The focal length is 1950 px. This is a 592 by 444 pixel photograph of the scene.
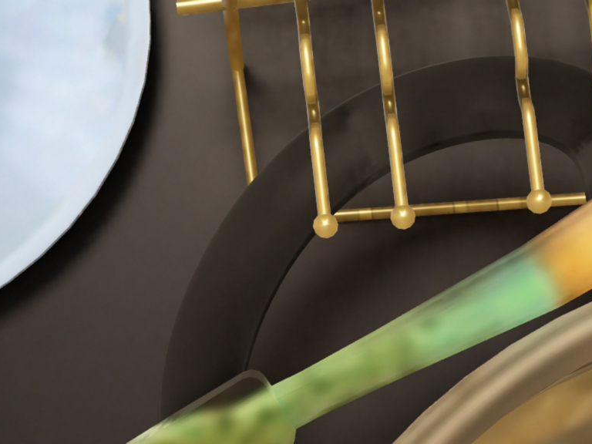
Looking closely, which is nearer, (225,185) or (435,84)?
(435,84)

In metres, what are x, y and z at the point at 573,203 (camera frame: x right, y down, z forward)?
(0.065, -0.004, 0.459)

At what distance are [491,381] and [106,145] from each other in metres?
0.131

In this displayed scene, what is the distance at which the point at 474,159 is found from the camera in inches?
18.27

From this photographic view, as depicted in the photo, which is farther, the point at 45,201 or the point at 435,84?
the point at 45,201

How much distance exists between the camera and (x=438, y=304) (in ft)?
1.150

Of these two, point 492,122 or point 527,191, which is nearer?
point 492,122

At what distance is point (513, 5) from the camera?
305 mm

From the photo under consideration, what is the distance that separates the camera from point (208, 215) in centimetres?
46.6

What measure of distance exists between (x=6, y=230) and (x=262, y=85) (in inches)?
2.80

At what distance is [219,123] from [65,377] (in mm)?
71

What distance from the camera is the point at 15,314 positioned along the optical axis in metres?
0.467

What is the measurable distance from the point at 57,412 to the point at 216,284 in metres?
0.116

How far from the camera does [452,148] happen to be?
1.524 ft

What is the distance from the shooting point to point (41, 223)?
1.455 feet

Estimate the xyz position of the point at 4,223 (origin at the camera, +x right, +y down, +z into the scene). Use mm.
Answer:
(-67, 0, 448)

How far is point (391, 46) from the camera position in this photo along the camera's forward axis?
1.533ft

